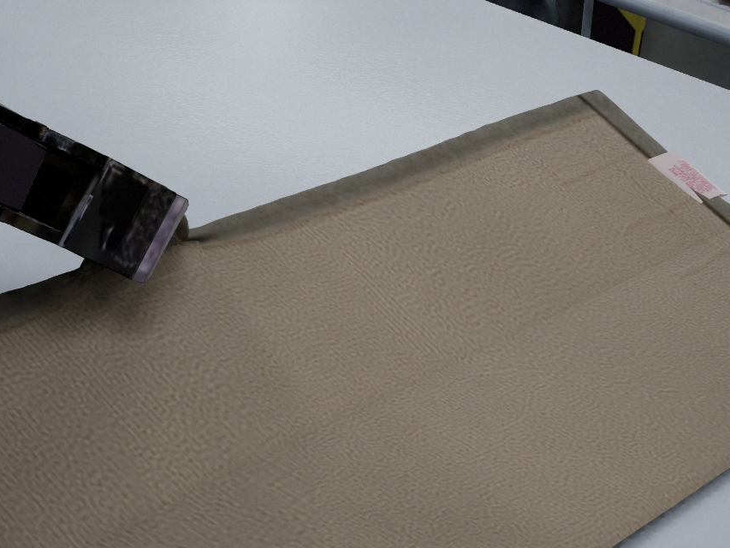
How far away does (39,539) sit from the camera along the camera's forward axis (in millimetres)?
474

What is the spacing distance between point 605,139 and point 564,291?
110 mm

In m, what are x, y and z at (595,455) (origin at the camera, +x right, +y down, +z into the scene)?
(0.068, 0.054, 0.565)

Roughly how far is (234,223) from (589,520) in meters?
0.152

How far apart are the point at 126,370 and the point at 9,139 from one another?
94mm

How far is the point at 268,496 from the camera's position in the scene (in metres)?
0.513

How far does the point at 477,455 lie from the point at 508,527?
3.5cm

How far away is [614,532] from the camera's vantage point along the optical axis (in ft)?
1.746

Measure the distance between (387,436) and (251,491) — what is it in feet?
0.180

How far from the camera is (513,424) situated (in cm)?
57.2

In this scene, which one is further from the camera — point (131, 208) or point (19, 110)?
point (19, 110)

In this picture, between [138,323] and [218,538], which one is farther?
[138,323]

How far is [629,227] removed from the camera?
70.1 cm

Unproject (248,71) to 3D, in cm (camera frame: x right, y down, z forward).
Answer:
(-5.4, -9.3, 88.0)

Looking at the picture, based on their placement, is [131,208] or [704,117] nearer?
[131,208]

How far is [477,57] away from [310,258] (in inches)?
13.93

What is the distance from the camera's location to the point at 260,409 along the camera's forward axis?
543 mm

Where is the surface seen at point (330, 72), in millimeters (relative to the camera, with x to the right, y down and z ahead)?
(-16, -94, 892)

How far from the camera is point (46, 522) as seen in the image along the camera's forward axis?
479 mm

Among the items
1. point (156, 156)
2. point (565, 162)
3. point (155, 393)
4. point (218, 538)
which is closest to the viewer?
point (218, 538)

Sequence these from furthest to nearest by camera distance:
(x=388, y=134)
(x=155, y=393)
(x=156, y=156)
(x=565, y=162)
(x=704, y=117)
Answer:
1. (x=704, y=117)
2. (x=388, y=134)
3. (x=156, y=156)
4. (x=565, y=162)
5. (x=155, y=393)

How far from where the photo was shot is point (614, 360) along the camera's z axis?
61.9cm

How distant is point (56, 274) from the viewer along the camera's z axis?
25.83 inches
